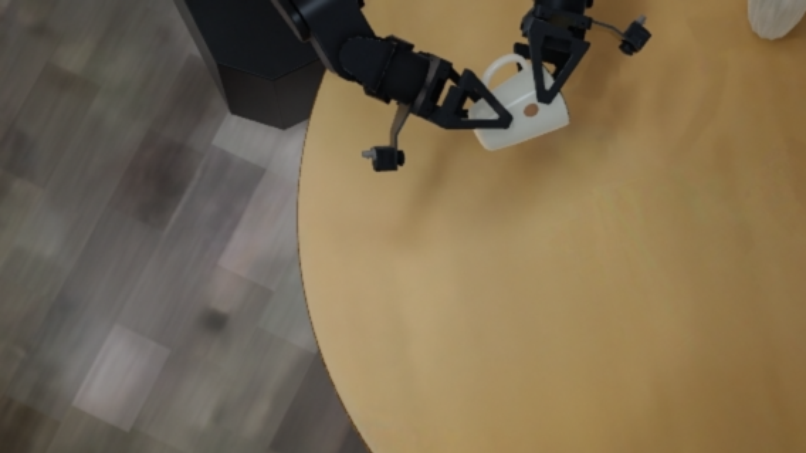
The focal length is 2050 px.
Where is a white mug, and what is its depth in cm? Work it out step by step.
Position in the image: (530, 125)
Edge pixels: (498, 58), (528, 138)
Apparent size = √((528 - 498)² + (138 - 58)²) = 85 px
Actual size ≈ 9.3 cm
Depth = focal length · actual size / apparent size = 2050 · 9.3 / 85 = 224.3 cm
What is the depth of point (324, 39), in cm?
215.3
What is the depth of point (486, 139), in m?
2.221
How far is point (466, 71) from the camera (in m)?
2.167
